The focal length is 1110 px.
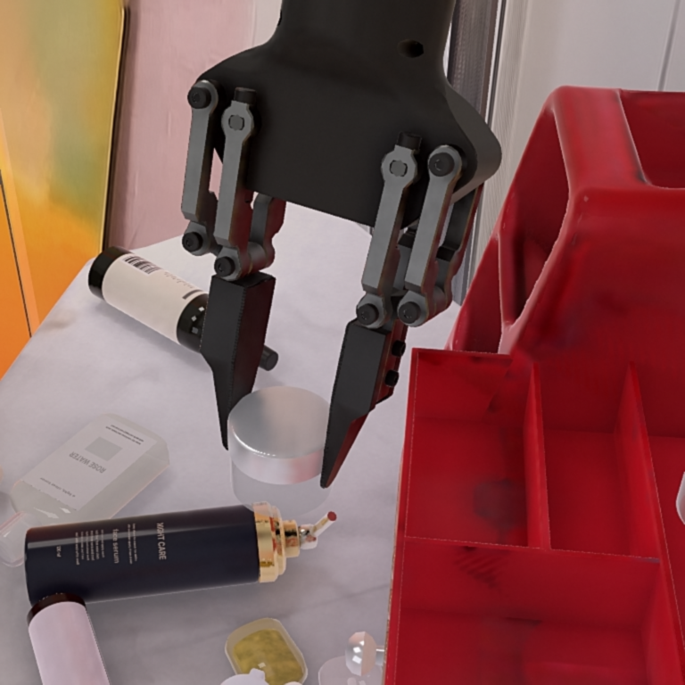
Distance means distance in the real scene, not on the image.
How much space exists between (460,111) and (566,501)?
0.197m

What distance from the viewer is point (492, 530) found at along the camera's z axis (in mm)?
438

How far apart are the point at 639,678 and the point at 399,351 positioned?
0.487 feet

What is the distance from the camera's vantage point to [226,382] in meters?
0.361

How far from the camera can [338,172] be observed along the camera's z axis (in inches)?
12.75

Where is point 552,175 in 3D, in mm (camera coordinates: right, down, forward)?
(103, -82, 545)

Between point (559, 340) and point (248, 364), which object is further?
point (559, 340)

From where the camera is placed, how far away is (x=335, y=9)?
300mm

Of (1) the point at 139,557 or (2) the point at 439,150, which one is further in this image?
(1) the point at 139,557

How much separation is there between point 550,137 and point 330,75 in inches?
9.49

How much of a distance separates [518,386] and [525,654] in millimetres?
122

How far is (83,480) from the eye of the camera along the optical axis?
0.627 meters

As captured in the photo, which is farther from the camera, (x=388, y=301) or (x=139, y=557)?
(x=139, y=557)

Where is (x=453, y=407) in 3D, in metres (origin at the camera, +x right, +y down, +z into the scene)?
(0.048, 0.028, 0.485)

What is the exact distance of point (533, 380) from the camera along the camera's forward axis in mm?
456

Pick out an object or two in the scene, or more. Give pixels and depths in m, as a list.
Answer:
- small jar (310,496): 0.363 m
- navy bottle (110,555): 0.567 m
- pink-labeled brown bottle (60,629): 0.540 m
- translucent bottle (62,488): 0.622 m

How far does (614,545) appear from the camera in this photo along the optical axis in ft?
1.419

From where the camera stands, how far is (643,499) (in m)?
0.413
